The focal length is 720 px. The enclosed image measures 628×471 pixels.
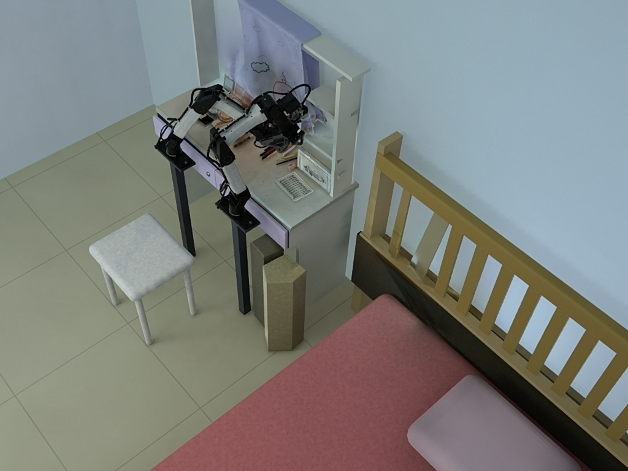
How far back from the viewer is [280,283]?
10.029 ft

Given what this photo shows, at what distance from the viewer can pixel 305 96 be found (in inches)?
110.76

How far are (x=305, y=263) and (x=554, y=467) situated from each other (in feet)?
4.467

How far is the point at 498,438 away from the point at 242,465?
95.0 cm

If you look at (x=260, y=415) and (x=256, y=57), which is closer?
(x=260, y=415)

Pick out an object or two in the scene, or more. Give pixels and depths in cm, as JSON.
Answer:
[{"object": "lash tray", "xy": [294, 181], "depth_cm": 318.9}, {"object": "stool", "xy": [152, 265], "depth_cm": 322.3}, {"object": "cardboard box", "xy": [283, 322], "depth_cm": 329.5}]

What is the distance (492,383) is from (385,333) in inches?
18.80

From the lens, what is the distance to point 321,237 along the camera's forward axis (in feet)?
10.774

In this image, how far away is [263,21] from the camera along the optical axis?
294.3cm

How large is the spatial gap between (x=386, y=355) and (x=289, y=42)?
4.371 ft

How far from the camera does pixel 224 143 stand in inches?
105.16

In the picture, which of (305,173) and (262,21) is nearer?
(262,21)

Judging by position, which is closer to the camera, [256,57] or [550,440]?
[550,440]

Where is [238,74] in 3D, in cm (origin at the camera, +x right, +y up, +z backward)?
(-35.3, 75.6, -339.7)

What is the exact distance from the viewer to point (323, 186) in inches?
124.59

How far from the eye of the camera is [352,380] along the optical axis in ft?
9.567

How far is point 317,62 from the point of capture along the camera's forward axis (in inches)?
115.08

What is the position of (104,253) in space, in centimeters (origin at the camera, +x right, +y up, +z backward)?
(-94.3, -8.1, -325.7)
